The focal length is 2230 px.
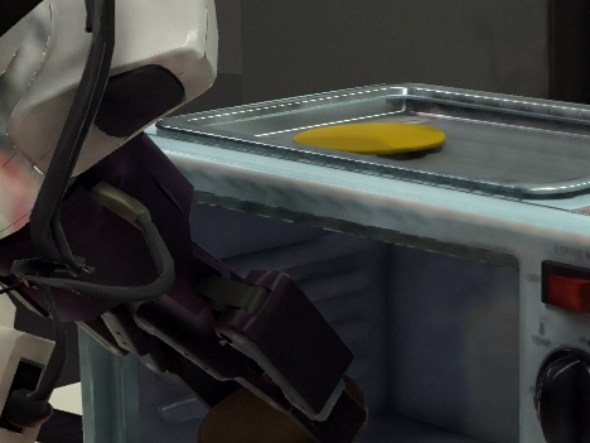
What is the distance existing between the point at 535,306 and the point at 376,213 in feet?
0.264

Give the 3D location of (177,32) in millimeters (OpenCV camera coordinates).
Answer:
(-38, -61, 717)

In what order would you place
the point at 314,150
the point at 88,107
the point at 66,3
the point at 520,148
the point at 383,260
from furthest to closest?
1. the point at 383,260
2. the point at 520,148
3. the point at 314,150
4. the point at 66,3
5. the point at 88,107

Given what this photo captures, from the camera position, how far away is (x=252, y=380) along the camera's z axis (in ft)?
2.668

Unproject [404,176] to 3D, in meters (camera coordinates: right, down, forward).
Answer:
(0.040, -0.017, 0.828)

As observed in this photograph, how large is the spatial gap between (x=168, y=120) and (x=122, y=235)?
7.29 inches

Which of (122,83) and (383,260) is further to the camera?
(383,260)

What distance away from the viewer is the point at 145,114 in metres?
0.726

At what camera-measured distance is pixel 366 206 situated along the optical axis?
31.80 inches

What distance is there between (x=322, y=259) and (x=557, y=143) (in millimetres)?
147

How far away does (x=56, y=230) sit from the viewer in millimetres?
692

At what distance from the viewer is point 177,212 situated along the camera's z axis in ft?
2.562

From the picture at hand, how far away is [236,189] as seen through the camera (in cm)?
86.3

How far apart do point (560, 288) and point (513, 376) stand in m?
0.273

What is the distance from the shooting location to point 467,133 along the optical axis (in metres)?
0.956

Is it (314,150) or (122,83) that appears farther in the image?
(314,150)

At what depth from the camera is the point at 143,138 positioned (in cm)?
78.2
